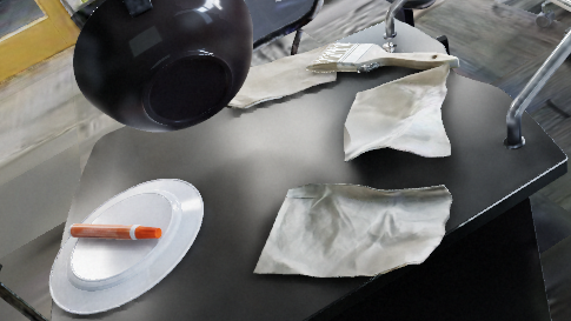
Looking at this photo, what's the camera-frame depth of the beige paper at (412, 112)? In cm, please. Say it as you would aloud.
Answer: fifty-six centimetres
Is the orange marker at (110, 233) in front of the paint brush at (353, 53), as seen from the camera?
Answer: yes
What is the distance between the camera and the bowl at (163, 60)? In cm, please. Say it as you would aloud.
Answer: fifty centimetres
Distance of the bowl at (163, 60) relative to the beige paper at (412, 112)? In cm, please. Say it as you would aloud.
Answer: twenty-six centimetres
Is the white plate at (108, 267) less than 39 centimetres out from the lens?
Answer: no
